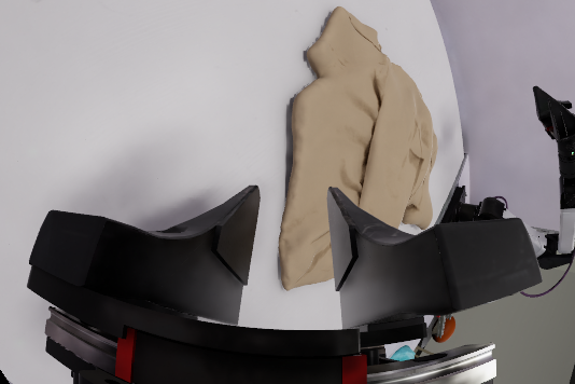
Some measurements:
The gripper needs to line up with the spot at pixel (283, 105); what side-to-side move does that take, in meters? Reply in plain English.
Looks like 0.013 m left.
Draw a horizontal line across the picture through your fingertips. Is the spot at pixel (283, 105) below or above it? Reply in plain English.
In the picture, the spot at pixel (283, 105) is above the fingertips.
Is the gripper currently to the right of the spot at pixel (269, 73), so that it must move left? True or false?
True.
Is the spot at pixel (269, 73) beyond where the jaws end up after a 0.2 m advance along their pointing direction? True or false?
False.
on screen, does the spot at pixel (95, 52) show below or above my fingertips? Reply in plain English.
The spot at pixel (95, 52) appears above the fingertips in the shot.
